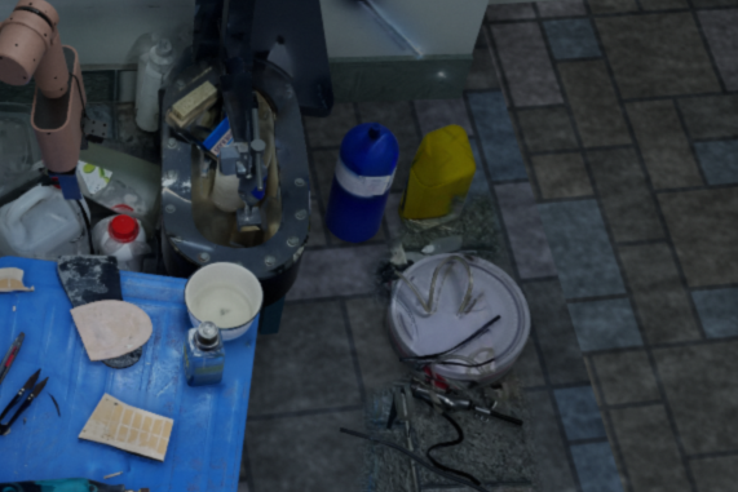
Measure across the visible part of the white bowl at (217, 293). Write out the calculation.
Real size ≈ 11.7 cm
Edge pixels: (186, 282), (257, 314)
Size in the image = √((257 − 186)² + (314 − 282)²) = 78 px
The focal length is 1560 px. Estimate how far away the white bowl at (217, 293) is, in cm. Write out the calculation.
Distance from the camera = focal length × real size ÷ size in the image = 1560 × 11.7 ÷ 78 = 234.0 cm
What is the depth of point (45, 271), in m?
2.391
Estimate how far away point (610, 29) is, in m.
3.423
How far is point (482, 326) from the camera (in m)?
2.928
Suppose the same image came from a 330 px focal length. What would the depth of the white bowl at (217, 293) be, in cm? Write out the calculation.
Distance from the camera = focal length × real size ÷ size in the image = 330 × 11.7 ÷ 78 = 49.5 cm
